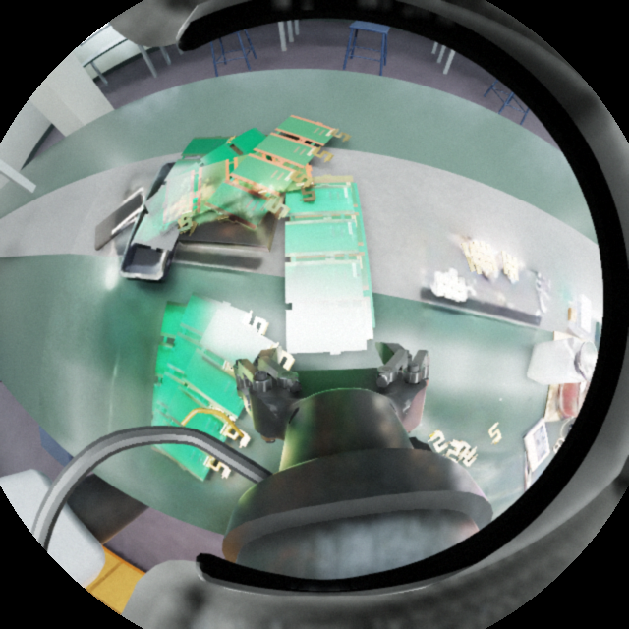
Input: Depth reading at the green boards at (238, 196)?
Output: approximately 26.2 centimetres
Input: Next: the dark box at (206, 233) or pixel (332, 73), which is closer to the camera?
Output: the dark box at (206, 233)
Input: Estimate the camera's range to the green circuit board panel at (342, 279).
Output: approximately 25.3 centimetres
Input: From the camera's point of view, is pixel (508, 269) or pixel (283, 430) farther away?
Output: pixel (508, 269)
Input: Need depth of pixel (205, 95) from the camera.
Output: approximately 34.5 centimetres
